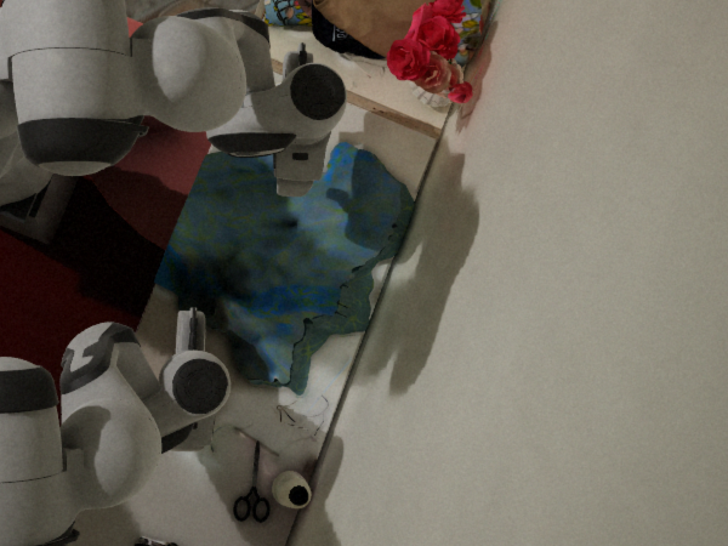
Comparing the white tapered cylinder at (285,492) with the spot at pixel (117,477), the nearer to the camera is the spot at pixel (117,477).
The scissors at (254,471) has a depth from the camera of 1.78 metres.
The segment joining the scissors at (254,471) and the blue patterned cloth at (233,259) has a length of 0.32 metres.
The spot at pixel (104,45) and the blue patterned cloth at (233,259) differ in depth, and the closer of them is the spot at pixel (104,45).
